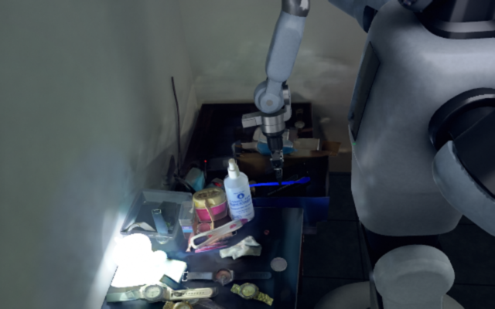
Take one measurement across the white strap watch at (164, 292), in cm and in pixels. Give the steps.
Actual span ≈ 23.8 cm
Edges: (125, 292), (217, 292)
Span in the image = 217 − 125 = 92 px
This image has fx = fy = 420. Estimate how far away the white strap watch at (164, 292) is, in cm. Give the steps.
Distance from the camera = focal length × actual span / span in the image = 420 × 23.8 / 92 = 108.7 cm
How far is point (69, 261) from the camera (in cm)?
92.7
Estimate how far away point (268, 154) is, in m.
1.54
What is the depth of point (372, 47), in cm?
62.8
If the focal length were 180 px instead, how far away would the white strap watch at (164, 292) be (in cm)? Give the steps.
Distance from the camera = focal length × actual span / span in the image = 180 × 23.8 / 92 = 46.6 cm
